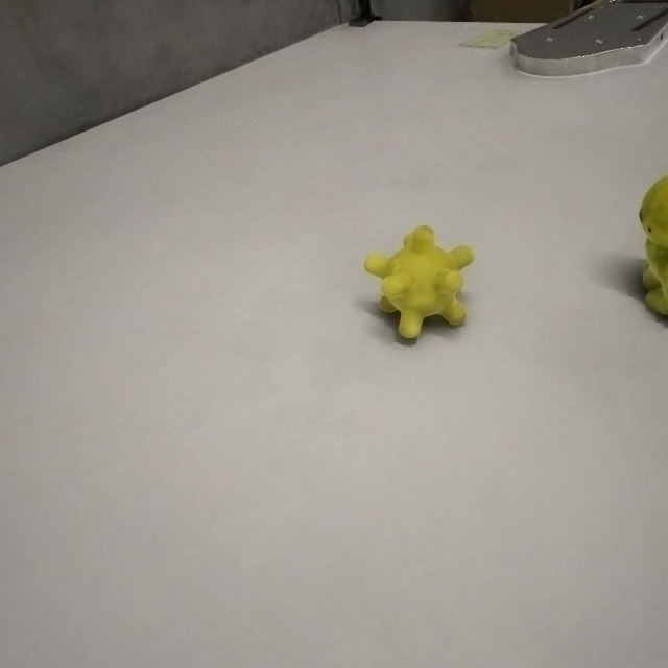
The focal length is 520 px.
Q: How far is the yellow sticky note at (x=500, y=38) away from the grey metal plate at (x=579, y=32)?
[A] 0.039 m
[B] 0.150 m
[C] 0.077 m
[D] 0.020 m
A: B
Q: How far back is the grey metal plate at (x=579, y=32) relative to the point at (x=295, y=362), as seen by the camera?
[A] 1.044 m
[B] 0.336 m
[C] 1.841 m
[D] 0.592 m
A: B
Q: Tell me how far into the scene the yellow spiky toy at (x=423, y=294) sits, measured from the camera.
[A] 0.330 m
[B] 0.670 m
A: A
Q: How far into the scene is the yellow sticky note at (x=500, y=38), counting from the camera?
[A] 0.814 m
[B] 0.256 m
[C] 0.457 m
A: A
